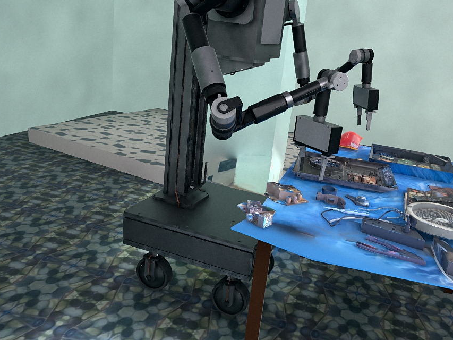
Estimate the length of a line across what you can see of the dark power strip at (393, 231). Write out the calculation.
Actual span ≈ 16.7 cm
Endpoints: (361, 222), (425, 241)
Apparent span = √((425 - 361)² + (241 - 222)²) = 67 px
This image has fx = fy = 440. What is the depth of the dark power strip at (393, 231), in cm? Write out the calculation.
Distance from the camera = focal length · actual span / apparent span = 440 · 16.7 / 67 = 109.7 cm
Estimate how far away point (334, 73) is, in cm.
122.2
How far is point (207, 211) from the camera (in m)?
1.77
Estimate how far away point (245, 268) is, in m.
1.56
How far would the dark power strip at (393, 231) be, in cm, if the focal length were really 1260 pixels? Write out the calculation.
Distance from the camera = focal length · actual span / apparent span = 1260 · 16.7 / 67 = 314.1 cm
